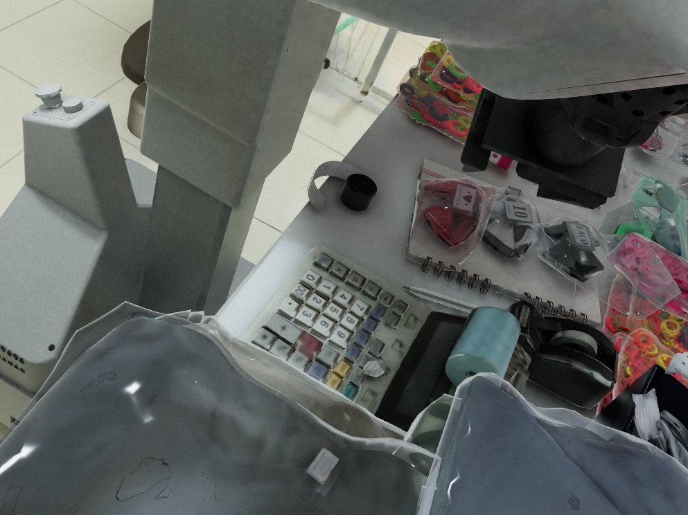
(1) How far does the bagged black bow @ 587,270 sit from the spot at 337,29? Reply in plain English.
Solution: distance from the spot at 337,29 to the bagged black bow @ 587,270 is roughly 2.049 meters
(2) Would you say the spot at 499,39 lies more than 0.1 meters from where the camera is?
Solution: yes
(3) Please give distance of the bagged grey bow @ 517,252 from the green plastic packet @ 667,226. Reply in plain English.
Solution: The distance separating the bagged grey bow @ 517,252 and the green plastic packet @ 667,226 is roughly 0.216 meters.
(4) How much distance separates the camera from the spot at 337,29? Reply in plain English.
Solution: The camera's distance to the spot at 337,29 comes out to 2.511 meters.
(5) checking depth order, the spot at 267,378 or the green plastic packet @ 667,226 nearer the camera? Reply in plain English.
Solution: In the comparison between the spot at 267,378 and the green plastic packet @ 667,226, the closer to the camera is the spot at 267,378.
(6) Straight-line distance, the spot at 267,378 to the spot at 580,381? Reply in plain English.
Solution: In the real scene, the spot at 267,378 and the spot at 580,381 are separated by 0.295 meters, point to point.
